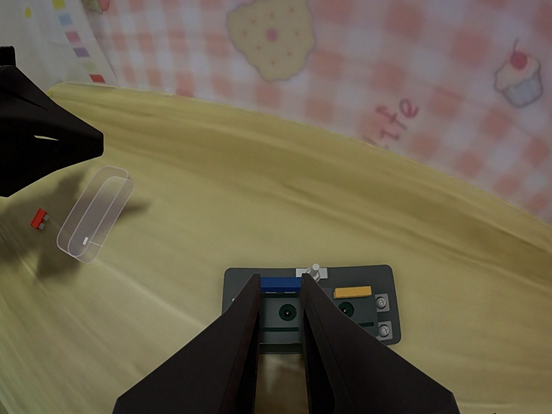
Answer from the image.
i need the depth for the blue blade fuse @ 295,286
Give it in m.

Close to 0.102 metres.

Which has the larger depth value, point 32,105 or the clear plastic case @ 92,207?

The clear plastic case @ 92,207, by depth.

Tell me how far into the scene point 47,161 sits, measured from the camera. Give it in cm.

It's roughly 10.1 centimetres from the lens.

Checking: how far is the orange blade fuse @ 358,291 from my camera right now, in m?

0.117 metres or so.

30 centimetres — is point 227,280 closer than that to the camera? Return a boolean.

true

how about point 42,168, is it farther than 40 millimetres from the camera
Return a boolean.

true

